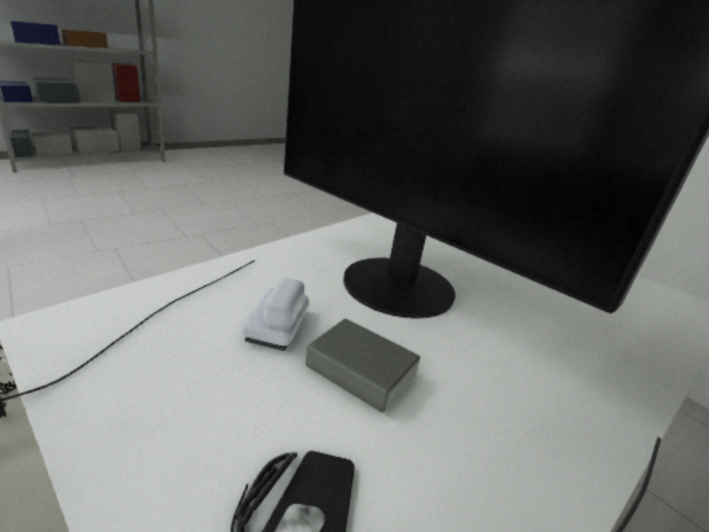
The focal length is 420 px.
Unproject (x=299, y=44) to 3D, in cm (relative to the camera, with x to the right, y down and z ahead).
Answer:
(-10.2, -39.7, 73.3)

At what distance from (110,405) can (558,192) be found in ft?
1.860

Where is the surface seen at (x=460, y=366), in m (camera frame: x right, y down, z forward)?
(0.141, 0.139, 0.596)

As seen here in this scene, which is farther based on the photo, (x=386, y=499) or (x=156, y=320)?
(x=156, y=320)

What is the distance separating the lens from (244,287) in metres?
0.694

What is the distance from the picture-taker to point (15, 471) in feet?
3.395

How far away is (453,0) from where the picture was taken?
21.08 inches

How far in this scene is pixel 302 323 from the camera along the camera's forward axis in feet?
2.059

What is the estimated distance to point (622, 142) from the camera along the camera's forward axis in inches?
18.16

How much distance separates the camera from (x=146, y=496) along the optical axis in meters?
0.359

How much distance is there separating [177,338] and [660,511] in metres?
1.466

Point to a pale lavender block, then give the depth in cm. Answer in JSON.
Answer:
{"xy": [276, 319], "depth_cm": 54.4}

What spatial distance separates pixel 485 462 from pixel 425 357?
0.168 meters

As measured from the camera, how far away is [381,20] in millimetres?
611

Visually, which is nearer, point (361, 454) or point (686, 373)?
point (361, 454)

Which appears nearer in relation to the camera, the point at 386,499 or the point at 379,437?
the point at 386,499

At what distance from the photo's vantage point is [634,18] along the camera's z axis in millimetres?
429

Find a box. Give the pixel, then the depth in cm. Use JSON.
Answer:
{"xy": [330, 355], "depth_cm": 51.8}

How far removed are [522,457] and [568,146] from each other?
34.5cm
